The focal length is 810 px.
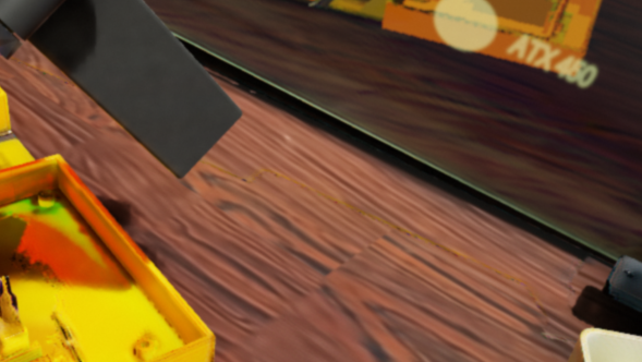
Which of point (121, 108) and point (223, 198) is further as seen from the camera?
point (223, 198)

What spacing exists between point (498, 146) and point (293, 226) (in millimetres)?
82

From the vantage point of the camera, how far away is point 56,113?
33.6cm

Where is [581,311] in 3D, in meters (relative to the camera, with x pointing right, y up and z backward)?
(0.087, -0.044, -0.273)

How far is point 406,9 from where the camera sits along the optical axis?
307 millimetres

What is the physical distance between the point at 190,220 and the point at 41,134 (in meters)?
0.080

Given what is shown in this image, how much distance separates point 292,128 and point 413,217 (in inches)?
2.89

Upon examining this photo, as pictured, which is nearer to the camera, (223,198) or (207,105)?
(207,105)

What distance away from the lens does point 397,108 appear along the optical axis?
32.7 cm

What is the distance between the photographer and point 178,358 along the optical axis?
21.6 cm

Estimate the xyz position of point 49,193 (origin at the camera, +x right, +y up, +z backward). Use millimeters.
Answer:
(-94, -4, -280)

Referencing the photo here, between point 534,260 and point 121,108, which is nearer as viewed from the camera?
point 121,108

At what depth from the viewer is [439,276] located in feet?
0.916

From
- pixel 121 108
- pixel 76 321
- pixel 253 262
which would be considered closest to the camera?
pixel 121 108

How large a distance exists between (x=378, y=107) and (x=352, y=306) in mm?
101

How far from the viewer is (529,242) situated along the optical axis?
30.2 cm

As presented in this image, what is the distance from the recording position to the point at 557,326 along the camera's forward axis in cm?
26.6

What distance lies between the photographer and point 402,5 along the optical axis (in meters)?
0.307

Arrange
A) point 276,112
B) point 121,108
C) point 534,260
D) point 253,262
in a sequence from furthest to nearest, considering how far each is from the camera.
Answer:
point 276,112 > point 534,260 > point 253,262 > point 121,108

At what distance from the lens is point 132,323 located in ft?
0.786

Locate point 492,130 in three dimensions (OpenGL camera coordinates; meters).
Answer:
(0.063, 0.019, -0.305)

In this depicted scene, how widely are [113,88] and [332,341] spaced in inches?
4.24

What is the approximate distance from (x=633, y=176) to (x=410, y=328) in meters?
0.094
